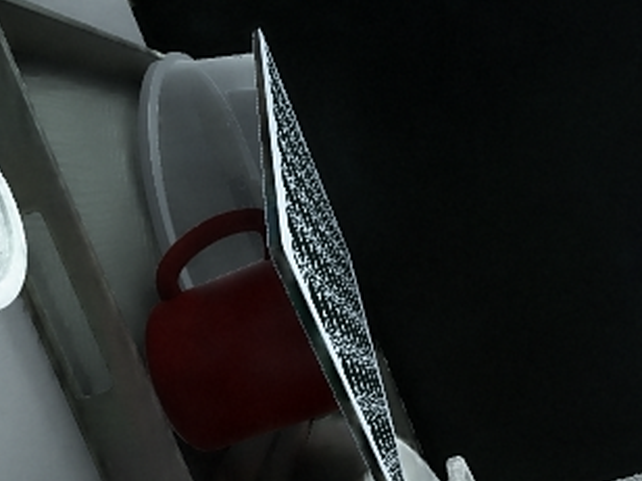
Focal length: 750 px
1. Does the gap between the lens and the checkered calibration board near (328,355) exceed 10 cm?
yes
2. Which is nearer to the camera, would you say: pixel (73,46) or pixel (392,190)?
pixel (73,46)
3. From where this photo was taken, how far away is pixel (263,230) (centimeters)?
around 39.3 cm
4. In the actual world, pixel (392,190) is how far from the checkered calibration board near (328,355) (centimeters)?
around 41.5 cm
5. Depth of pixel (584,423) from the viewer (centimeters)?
around 69.9 cm
